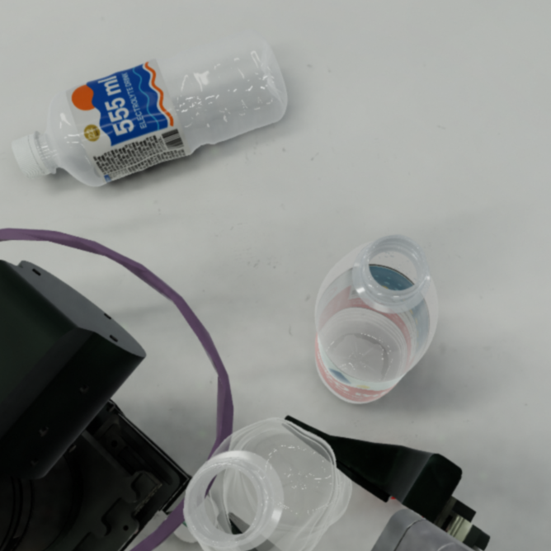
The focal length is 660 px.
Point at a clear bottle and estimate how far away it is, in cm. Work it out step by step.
Pixel: (246, 84)
Opposite edges: (33, 154), (279, 68)
Span in the image = sqrt((279 - 33)**2 + (154 - 68)**2) = 261 px
True span ~ 18.6 cm
Distance = focal length * true span / span in the image = 660 * 18.6 / 261 = 47.0 cm
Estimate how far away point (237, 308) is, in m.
0.487
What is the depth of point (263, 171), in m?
0.521
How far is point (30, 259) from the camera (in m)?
0.494
